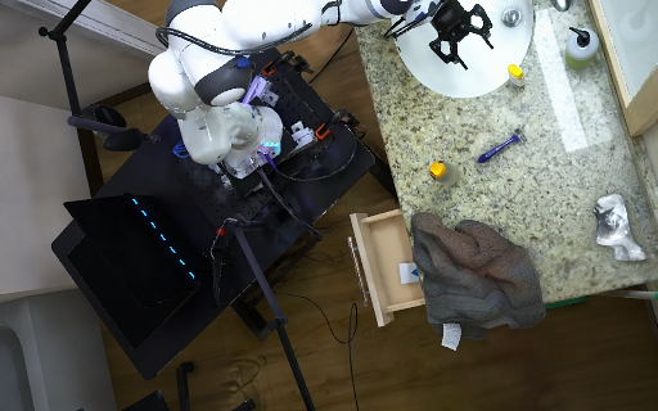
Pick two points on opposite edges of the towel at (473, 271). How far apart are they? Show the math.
Real size ~ 26.4 cm
Opposite edges: (424, 284), (530, 257)
Size in pixels = sqrt((530 - 424)**2 + (284 - 257)**2) = 109 px
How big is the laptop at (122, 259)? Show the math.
Real size ~ 41.6 cm
Opposite edges: (77, 200), (168, 318)
Size in pixels = sqrt((168 - 77)**2 + (318 - 200)**2) = 149 px
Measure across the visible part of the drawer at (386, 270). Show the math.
Real size ~ 26.3 cm
Opposite edges: (372, 215), (396, 310)
Size in pixels = sqrt((396 - 372)**2 + (310 - 215)**2) = 98 px
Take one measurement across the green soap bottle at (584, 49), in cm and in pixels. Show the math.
Real size ~ 6.5 cm
Opposite edges: (566, 44), (596, 53)
Size in pixels = sqrt((596 - 566)**2 + (53 - 44)**2) = 31 px
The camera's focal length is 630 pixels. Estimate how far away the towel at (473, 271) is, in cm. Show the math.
Depth = focal length * real size / size in pixels = 630 * 26.4 / 109 = 152.6 cm
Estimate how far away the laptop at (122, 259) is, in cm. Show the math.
Depth = focal length * real size / size in pixels = 630 * 41.6 / 149 = 175.9 cm
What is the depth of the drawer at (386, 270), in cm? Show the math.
Depth = focal length * real size / size in pixels = 630 * 26.3 / 98 = 169.1 cm
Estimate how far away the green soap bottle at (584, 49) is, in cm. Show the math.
Depth = focal length * real size / size in pixels = 630 * 6.5 / 31 = 132.1 cm
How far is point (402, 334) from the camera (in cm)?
244.7
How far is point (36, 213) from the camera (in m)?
2.50
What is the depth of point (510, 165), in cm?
152.3
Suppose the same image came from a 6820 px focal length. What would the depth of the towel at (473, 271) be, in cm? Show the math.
Depth = focal length * real size / size in pixels = 6820 * 26.4 / 109 = 1651.8 cm
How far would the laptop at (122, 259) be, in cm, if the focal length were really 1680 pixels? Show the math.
Depth = focal length * real size / size in pixels = 1680 * 41.6 / 149 = 469.0 cm
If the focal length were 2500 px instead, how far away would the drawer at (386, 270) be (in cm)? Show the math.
Depth = focal length * real size / size in pixels = 2500 * 26.3 / 98 = 670.9 cm
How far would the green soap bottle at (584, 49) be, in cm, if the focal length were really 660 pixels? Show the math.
Depth = focal length * real size / size in pixels = 660 * 6.5 / 31 = 138.4 cm
